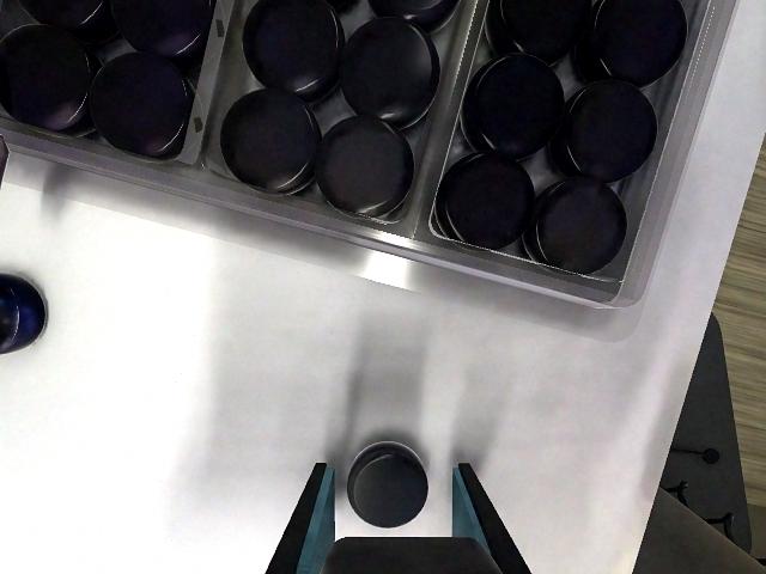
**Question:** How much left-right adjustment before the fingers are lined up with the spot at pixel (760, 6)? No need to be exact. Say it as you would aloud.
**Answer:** Right: six inches.

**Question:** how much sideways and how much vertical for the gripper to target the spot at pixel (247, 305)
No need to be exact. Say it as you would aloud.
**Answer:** Left: two inches, up: three inches.

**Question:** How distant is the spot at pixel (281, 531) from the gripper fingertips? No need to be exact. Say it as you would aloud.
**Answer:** Two inches.

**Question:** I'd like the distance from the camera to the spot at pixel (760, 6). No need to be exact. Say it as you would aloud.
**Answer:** Four inches.

